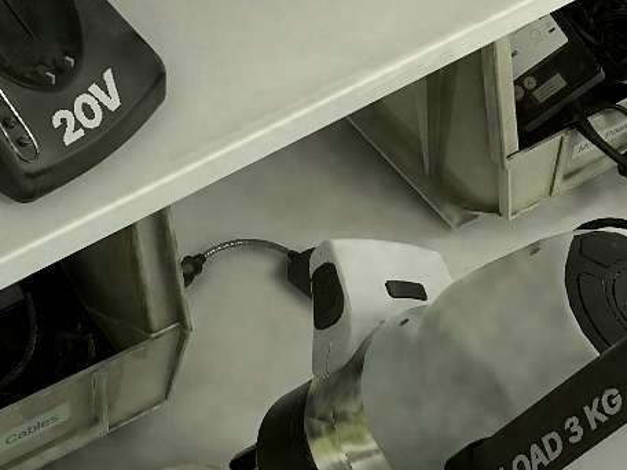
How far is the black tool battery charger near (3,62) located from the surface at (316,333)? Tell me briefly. Estimated: 198 mm.
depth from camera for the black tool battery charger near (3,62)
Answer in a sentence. Its depth is about 657 mm.
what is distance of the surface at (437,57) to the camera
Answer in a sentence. It's roughly 743 mm from the lens.
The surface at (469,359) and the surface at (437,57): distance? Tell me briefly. Estimated: 144 mm.
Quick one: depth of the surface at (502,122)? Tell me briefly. Estimated at 1003 mm.
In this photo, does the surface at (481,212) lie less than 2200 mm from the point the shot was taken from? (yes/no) Yes
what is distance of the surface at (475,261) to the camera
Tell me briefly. 1089 mm or so.
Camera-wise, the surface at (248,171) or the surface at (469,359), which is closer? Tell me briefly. the surface at (469,359)
